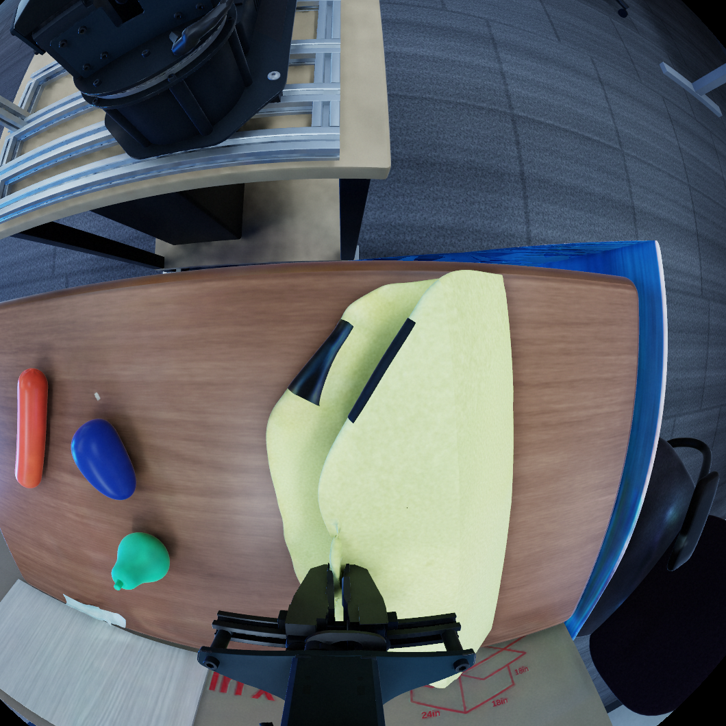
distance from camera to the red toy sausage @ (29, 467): 16.4 cm.
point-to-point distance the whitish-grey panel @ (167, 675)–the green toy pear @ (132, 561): 17.0 cm.
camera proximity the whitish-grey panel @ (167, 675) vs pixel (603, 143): The whitish-grey panel @ (167, 675).
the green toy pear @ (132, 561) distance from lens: 16.3 cm.
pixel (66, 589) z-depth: 20.6 cm.
